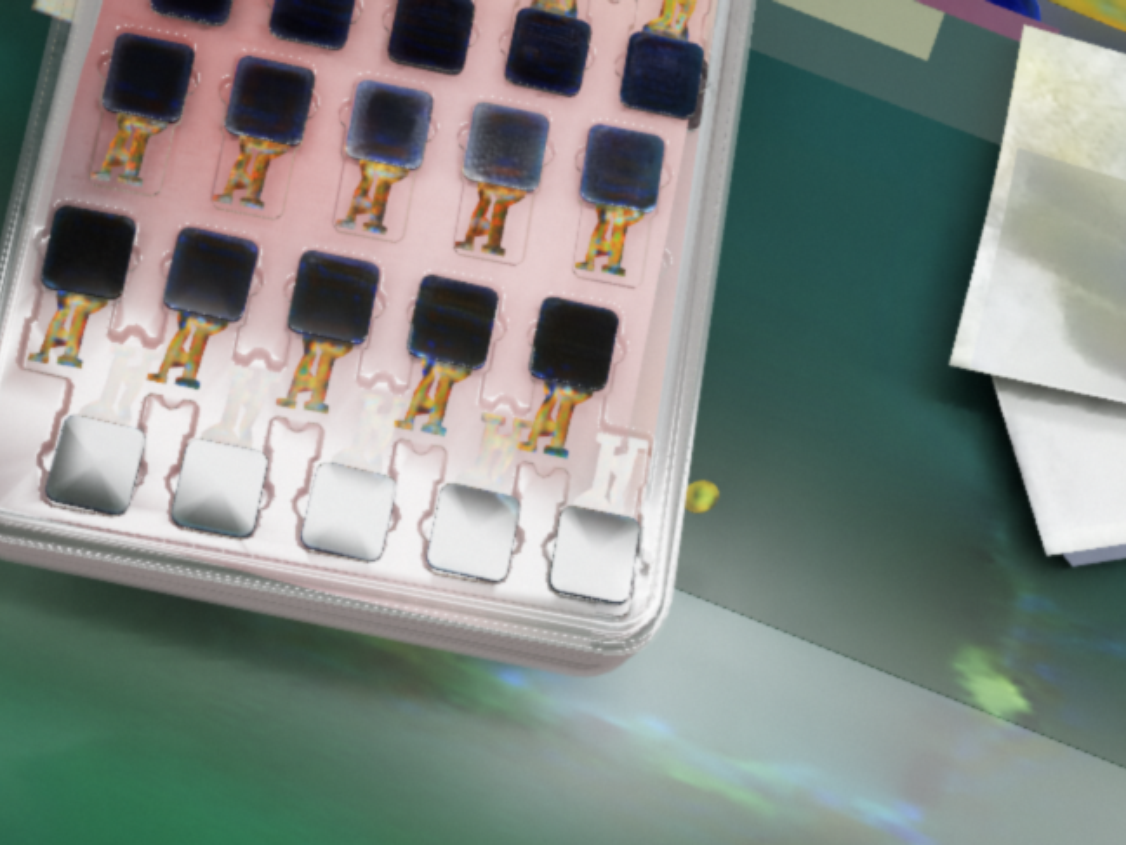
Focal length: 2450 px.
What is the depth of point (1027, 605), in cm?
111.8
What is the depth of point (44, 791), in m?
1.027
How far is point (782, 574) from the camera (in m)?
1.105
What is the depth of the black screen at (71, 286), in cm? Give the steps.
True span ≈ 3.3 cm
Opposite edges: (41, 281), (119, 296)
Span in the image = √((119 - 41)² + (296 - 281)²) = 79 px
Depth = focal length · true span / span in the image = 2450 · 3.3 / 79 = 102.3 cm
